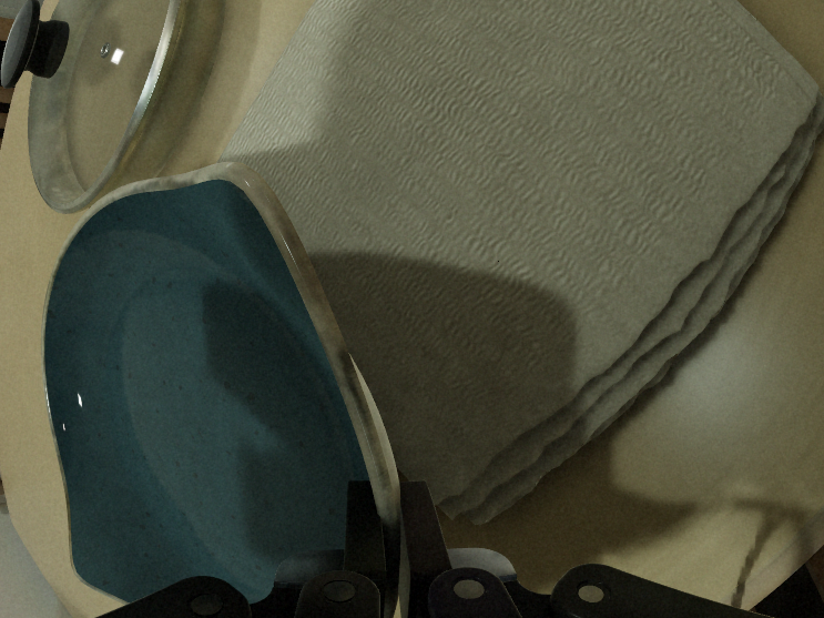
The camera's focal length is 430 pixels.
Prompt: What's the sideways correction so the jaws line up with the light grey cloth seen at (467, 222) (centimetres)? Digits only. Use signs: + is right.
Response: +2.7

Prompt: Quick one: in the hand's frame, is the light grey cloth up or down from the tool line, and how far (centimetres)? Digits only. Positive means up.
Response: +7.5

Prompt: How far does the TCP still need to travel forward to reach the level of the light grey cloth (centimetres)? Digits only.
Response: 3.7

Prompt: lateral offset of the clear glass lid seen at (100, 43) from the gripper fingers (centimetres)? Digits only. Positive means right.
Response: -13.9

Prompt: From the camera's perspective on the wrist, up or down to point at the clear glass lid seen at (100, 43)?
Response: up

